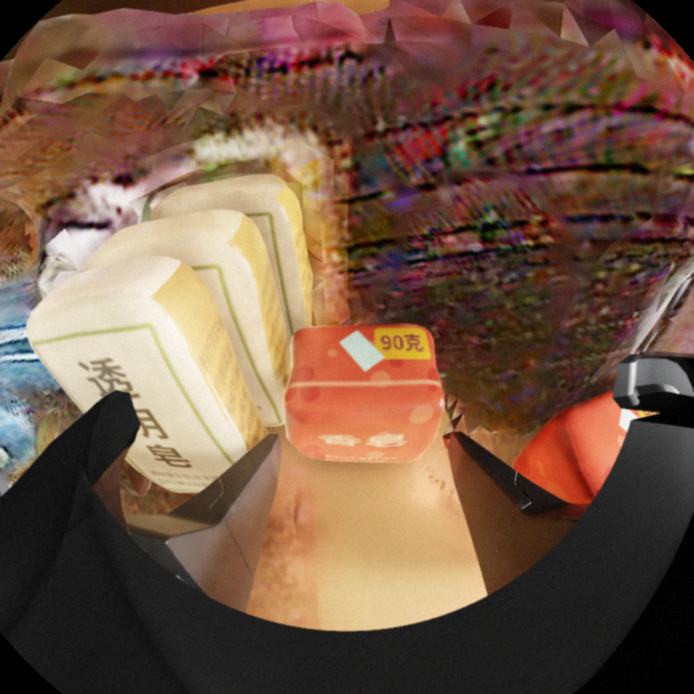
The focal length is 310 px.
Depth reading at the red packet at (388, 371)? (Unit: centimetres) Answer: 12.2cm.
is pixel (305, 222) nearer to camera compared to pixel (431, 178)
Reply YES or NO. Answer: NO.
In terms of distance from the camera, does pixel (454, 327) exceed pixel (565, 238)? Reply YES or NO. Answer: YES.
quick q: pixel (53, 270) farther from cam than pixel (220, 182)? Reply YES or NO. Answer: NO.
